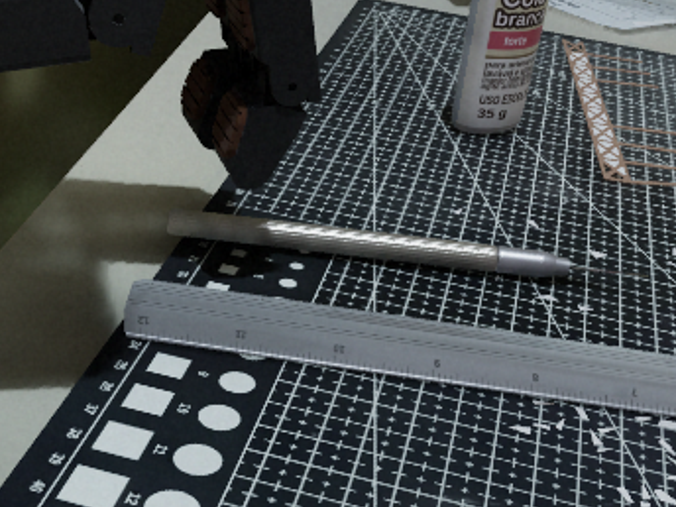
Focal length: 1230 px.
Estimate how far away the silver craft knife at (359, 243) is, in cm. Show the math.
True size ~ 14.1 cm
Edge pixels: (169, 221), (635, 275)
Size in the image = sqrt((635 - 169)**2 + (275 - 221)**2) = 469 px
Depth = focal length * true size / size in the image = 1230 * 14.1 / 469 = 37.0 cm
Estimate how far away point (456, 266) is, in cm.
37.0
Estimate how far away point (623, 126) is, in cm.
49.5
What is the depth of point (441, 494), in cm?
27.6
